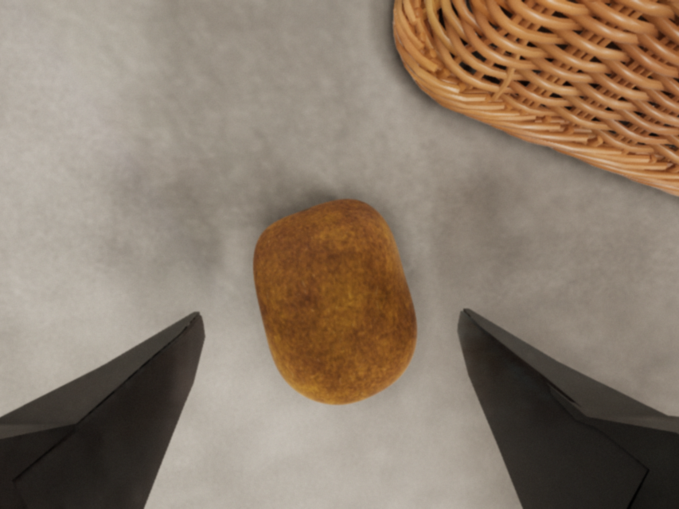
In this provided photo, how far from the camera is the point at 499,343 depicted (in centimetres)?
10.4

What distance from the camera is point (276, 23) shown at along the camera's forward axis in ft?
0.50

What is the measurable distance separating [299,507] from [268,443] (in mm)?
34

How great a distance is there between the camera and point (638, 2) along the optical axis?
0.11m

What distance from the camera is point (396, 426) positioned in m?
0.17

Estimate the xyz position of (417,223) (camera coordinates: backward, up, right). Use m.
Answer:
(-0.163, 0.013, 0.033)

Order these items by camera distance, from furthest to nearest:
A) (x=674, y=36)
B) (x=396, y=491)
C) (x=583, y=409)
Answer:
(x=396, y=491) > (x=674, y=36) > (x=583, y=409)

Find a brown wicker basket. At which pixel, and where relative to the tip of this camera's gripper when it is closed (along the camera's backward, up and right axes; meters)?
[417,33], offset (-0.014, 0.108, 0.031)

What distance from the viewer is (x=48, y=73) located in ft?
0.50

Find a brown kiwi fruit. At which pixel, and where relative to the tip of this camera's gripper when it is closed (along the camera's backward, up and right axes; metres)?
(322, 290), offset (0.013, 0.014, -0.003)

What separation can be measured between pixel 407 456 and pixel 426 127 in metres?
0.14

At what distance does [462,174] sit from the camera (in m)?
0.16

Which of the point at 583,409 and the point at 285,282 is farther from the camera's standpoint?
the point at 285,282

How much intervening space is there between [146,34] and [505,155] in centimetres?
15.2

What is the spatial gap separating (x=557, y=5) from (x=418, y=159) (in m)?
0.07

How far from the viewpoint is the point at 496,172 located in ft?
0.53

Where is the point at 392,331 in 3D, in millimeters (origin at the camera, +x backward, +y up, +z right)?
(-127, -25, 17)

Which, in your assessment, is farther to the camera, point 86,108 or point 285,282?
point 86,108

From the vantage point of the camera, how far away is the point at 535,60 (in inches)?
5.22
